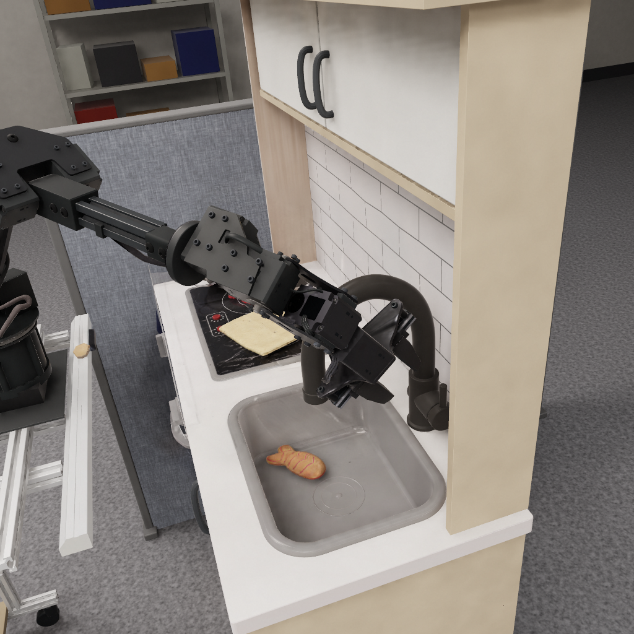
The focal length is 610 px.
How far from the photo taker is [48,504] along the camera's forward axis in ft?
4.914

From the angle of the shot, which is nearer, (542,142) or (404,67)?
(542,142)

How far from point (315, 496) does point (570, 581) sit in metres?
0.787

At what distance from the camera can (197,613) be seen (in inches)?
47.66

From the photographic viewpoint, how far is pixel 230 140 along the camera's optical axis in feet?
3.439

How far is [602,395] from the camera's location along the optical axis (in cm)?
167.4

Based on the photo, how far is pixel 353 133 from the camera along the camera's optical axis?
580 millimetres

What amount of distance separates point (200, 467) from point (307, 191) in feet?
1.703

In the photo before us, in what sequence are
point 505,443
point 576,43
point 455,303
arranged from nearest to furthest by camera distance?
point 576,43, point 455,303, point 505,443

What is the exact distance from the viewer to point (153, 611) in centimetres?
122.2

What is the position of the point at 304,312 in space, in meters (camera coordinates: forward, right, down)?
(0.433, -0.009, -0.003)

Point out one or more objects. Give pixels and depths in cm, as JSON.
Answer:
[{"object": "orange toy", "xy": [308, 470], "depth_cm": 69.5}, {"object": "black curved handle", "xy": [195, 488], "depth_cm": 71.9}, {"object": "tap lever", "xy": [442, 423], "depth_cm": 62.3}]

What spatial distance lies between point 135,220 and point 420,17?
260 millimetres

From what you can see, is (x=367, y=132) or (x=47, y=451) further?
(x=47, y=451)

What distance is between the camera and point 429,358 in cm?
62.4

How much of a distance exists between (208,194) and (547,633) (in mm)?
998

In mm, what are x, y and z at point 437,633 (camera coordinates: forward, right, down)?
(609, 120, 314)

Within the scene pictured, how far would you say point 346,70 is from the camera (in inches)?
22.10
